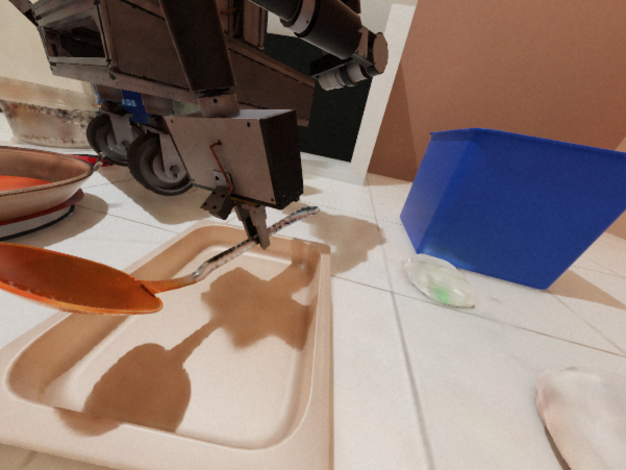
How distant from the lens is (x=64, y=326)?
0.602 ft

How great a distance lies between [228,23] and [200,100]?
0.634 meters

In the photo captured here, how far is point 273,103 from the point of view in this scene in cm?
59.0

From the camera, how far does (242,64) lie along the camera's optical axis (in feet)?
1.572

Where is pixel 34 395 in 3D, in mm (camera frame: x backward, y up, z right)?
(-154, -125, -216)

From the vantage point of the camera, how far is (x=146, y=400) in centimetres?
18.2

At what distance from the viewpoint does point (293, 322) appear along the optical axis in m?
0.286

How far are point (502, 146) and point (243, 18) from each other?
73.3 centimetres

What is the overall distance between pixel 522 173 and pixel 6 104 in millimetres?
1530

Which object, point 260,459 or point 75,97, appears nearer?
point 260,459

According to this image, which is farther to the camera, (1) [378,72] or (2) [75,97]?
(2) [75,97]

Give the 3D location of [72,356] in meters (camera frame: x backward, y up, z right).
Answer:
(-0.192, -0.118, -0.232)

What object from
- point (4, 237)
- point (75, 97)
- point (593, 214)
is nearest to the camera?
point (4, 237)

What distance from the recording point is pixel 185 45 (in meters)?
0.160

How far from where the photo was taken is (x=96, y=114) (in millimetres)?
852

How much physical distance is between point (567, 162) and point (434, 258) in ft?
0.917

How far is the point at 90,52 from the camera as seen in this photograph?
59.9 centimetres
